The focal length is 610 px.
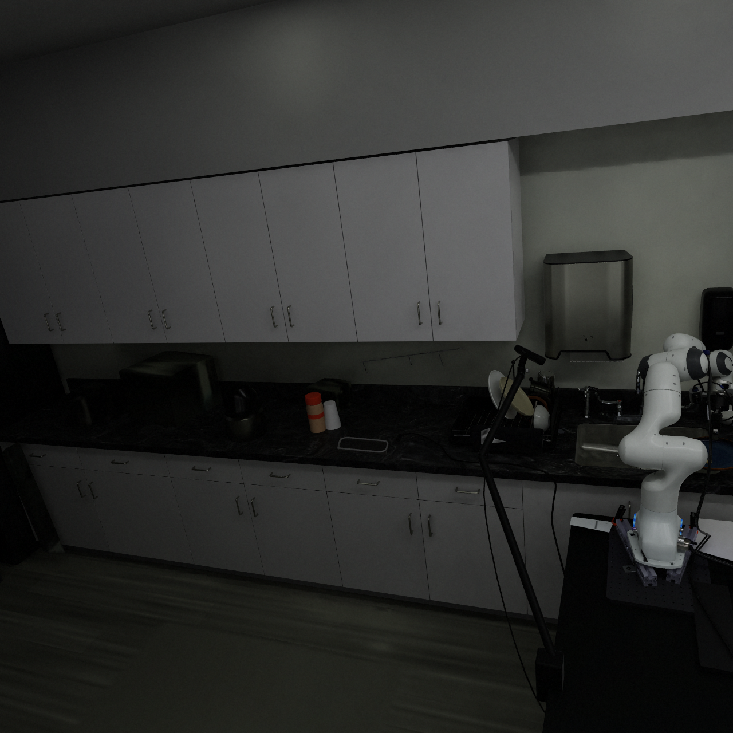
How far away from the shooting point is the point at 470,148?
2.367 metres

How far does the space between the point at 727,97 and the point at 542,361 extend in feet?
3.463

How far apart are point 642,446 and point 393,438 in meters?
1.209

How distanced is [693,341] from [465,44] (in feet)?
4.392

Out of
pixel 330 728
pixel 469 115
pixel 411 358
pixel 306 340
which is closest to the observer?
pixel 469 115

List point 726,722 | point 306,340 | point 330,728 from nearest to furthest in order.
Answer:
point 726,722
point 330,728
point 306,340

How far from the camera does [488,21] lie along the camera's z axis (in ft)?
7.117

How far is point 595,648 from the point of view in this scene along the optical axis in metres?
1.766

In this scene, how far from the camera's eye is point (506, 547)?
8.749 ft

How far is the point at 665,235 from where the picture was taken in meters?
2.543

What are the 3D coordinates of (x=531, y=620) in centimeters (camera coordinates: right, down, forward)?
(77.1, 119.0, 286.0)

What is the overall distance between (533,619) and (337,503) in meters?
1.066

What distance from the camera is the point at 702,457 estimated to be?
1.882 metres

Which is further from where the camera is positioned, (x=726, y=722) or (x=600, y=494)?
(x=600, y=494)

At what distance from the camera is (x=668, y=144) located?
2419mm

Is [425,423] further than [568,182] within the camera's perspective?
Yes

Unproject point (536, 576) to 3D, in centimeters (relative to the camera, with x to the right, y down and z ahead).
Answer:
(74.5, 91.8, 267.0)

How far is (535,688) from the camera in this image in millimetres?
2520

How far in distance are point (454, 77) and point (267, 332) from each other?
142.3 cm

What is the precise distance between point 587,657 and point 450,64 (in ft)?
6.703

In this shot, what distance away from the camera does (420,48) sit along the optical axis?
2.278 m

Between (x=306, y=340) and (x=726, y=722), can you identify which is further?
(x=306, y=340)

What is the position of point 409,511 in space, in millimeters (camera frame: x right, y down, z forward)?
(196, 656, 2772)
